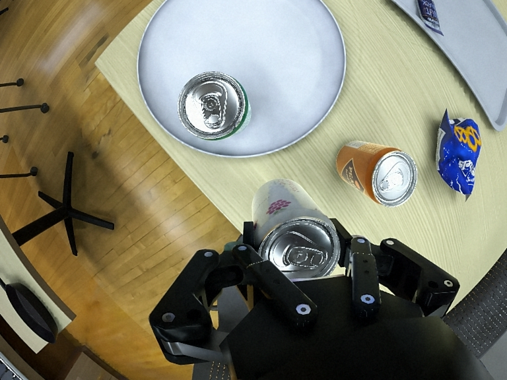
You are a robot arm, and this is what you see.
Sideways and up-down adjustment to point the claw at the blue snack bag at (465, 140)?
1) 26.9 cm left; 8.5 cm down 2) 26.9 cm right; 8.5 cm down 3) 26.9 cm left; 8.5 cm up 4) 26.9 cm right; 8.5 cm up
4
Sideways and up-down adjustment to point the claw at the green soda can at (199, 106)?
1) 7.0 cm left; 9.5 cm down 2) 7.0 cm left; 9.5 cm up 3) 7.0 cm right; 9.5 cm down 4) 7.0 cm right; 9.5 cm up
2
Sideways and up-down adjustment to point the claw at the nut bar?
1) 24.3 cm right; 26.8 cm up 2) 24.3 cm left; 26.8 cm up 3) 24.3 cm left; 26.8 cm down 4) 24.3 cm right; 26.8 cm down
1
